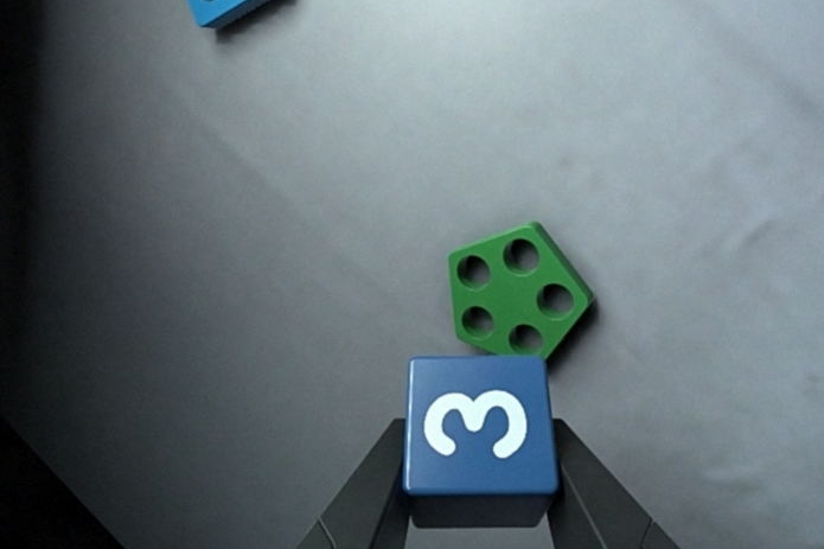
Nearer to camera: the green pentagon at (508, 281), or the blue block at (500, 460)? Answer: The blue block.
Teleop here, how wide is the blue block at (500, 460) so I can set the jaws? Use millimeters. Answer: Approximately 29 mm.
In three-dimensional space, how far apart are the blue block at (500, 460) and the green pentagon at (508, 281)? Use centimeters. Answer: Approximately 9.6 cm.
